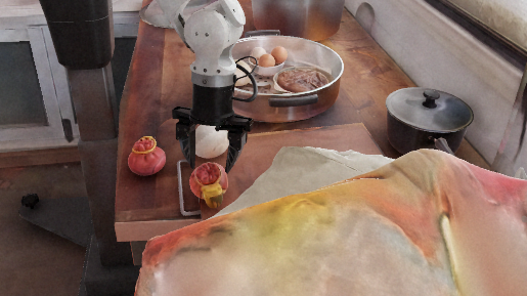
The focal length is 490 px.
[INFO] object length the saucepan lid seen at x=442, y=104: 0.6 feet
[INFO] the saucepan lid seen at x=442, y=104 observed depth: 3.5 feet
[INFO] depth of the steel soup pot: 5.0 feet
